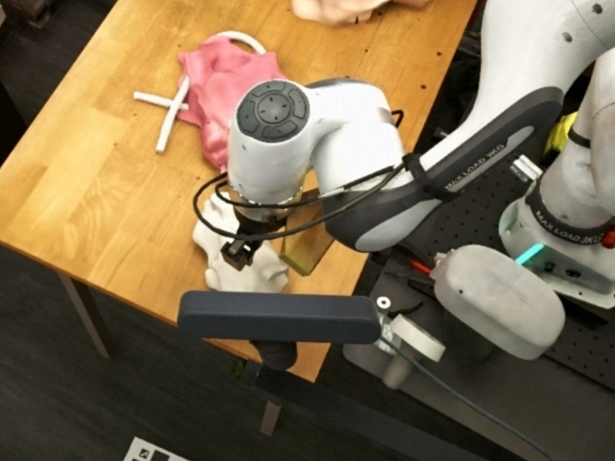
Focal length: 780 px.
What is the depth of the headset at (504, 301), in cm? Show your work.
True size ≈ 19.3 cm
Endpoints: (442, 258), (556, 338)
Apparent size = √((556 − 442)² + (338 − 258)²) = 139 px
Distance = focal length × true size ÷ apparent size = 780 × 19.3 ÷ 139 = 108.3 cm
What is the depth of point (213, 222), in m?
1.152
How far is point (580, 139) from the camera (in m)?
1.045
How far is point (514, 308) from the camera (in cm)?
103.3
